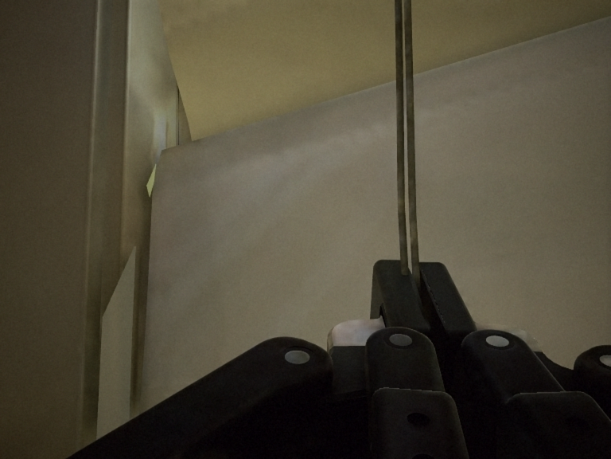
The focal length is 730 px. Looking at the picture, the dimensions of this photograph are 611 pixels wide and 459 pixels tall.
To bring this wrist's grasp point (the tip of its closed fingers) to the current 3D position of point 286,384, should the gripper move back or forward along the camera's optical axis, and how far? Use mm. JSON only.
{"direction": "back", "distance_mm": 60}

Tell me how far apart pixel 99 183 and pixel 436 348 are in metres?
0.245

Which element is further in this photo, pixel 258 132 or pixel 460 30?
pixel 258 132

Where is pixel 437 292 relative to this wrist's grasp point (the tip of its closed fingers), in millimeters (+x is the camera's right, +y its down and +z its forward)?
(4, -4, -21)

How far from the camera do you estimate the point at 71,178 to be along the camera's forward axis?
0.348 meters

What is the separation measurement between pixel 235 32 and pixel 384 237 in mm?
132

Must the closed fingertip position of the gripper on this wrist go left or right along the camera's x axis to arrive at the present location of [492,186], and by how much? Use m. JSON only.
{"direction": "right", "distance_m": 0.049}

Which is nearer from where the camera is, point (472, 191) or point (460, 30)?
point (472, 191)

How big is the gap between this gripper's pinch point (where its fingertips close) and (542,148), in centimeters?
13.4

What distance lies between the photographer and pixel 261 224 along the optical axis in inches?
12.75

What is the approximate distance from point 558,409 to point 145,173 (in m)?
0.296

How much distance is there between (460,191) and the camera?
288 mm

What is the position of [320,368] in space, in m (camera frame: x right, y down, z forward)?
(0.002, 0.022, 0.118)

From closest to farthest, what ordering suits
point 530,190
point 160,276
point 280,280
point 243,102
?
point 530,190 < point 280,280 < point 160,276 < point 243,102

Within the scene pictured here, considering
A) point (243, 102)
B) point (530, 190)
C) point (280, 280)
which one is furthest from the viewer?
point (243, 102)

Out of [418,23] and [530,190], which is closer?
[530,190]

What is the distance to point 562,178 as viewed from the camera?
10.69 inches

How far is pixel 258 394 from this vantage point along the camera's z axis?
0.110m

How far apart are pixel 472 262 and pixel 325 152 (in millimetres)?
86

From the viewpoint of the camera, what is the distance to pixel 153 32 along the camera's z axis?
403mm

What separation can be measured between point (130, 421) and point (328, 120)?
0.797 feet

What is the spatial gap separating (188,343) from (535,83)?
0.587 ft

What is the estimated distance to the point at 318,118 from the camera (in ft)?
1.099

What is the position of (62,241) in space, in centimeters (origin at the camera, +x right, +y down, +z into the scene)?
(-11.3, 0.6, 33.8)

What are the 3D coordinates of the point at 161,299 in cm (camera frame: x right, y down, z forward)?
(-6.5, 3.2, 33.1)

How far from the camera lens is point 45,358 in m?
0.322

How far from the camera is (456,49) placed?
1.040 feet
